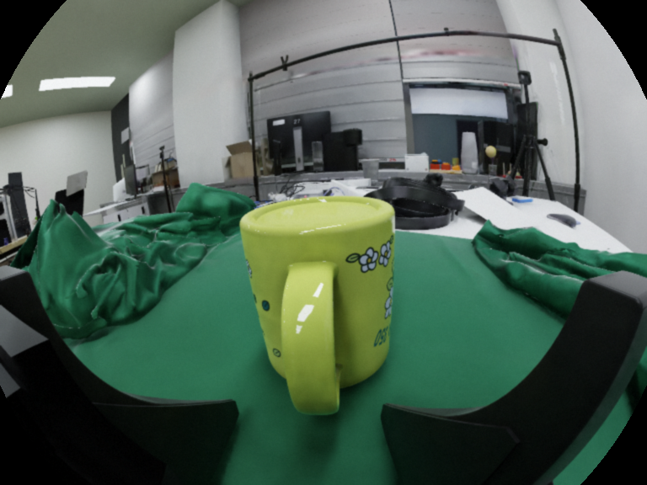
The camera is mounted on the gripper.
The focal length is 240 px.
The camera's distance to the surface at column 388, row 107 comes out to 1.578 m.
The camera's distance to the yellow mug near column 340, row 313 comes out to 0.105 m.
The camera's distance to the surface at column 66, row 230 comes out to 0.163 m.
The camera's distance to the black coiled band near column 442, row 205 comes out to 0.471 m.
